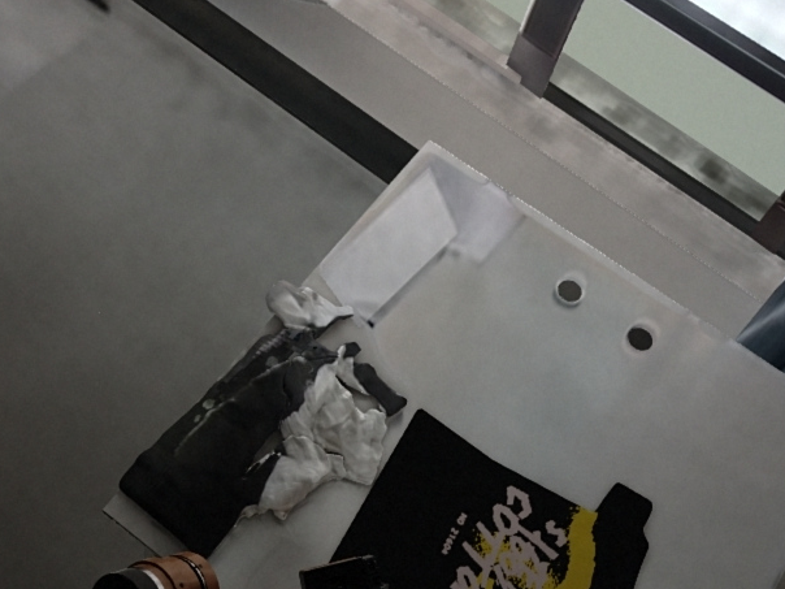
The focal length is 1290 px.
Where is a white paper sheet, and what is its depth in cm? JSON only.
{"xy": [365, 284], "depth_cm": 300.6}
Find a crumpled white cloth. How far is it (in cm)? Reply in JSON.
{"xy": [311, 310], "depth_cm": 291.5}
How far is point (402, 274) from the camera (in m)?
3.03
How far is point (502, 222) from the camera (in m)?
3.14
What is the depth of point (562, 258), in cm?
310.7
